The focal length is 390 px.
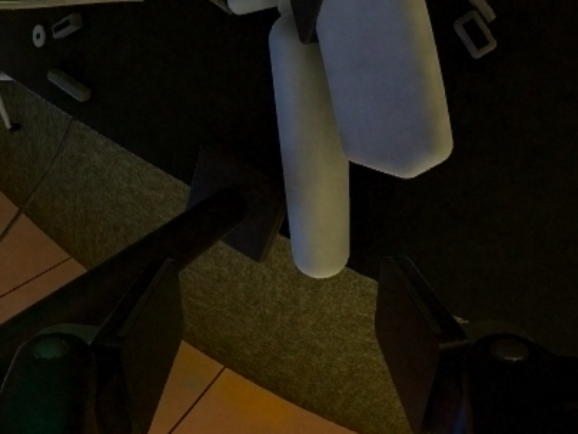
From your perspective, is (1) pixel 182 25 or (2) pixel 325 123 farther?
(1) pixel 182 25

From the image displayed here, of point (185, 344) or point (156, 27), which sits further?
point (185, 344)

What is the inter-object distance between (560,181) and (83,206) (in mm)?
1668

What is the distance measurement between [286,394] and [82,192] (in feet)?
3.81

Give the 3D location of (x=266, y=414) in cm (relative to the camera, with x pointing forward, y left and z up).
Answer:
(136.8, 7.9, -76.6)

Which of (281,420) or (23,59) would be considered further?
(281,420)

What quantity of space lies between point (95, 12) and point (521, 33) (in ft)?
0.88

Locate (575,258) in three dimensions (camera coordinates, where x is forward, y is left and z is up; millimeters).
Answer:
(169, -153, -30)

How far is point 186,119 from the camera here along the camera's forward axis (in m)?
0.23

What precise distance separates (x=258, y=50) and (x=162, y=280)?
0.15 m

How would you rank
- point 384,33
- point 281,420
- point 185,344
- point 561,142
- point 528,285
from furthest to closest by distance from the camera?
point 185,344, point 281,420, point 528,285, point 561,142, point 384,33

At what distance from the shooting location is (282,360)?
1.36 m

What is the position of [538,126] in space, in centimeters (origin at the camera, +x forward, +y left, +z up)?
(15.4, -11.9, 3.7)

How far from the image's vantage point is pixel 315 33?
5.23 inches

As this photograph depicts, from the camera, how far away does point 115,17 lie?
0.715 feet

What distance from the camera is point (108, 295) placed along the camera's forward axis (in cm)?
12.9

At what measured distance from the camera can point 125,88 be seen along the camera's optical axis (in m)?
0.24

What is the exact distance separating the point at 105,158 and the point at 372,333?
1114mm

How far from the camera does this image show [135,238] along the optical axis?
55.81 inches

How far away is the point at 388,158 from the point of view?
127mm

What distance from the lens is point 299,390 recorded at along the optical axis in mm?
1399

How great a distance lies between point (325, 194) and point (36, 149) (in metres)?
1.81

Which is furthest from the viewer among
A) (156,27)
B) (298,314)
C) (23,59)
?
(298,314)
